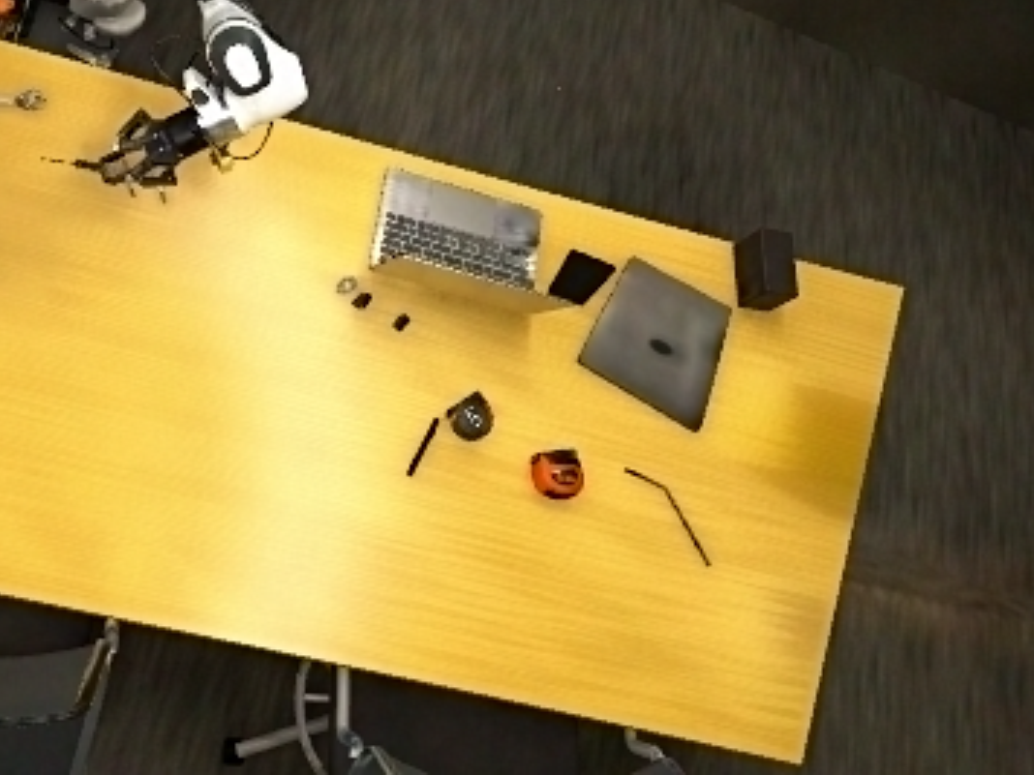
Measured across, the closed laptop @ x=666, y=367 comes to 0.8 ft.
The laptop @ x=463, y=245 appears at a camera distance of 7.2 ft.
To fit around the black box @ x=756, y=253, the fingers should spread 0.4 ft.
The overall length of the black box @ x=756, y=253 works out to 0.5 ft.
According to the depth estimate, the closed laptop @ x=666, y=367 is 7.3 ft from the camera.
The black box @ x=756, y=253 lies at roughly 7.5 ft from the camera.
